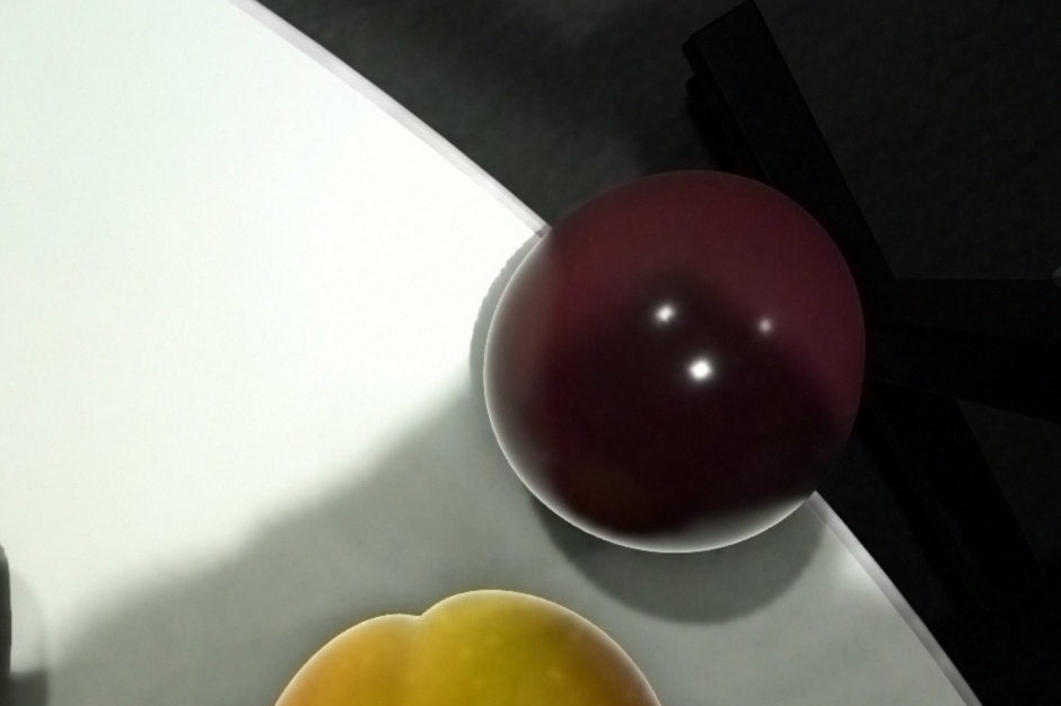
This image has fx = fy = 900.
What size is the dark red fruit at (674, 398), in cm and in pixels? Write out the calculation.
Physical size ≈ 5.0 cm
Endpoints: (674, 171), (674, 552)
Apparent size = 552 − 171 = 381 px
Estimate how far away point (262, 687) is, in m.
0.17
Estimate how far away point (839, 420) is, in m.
0.11
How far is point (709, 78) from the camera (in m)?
0.75
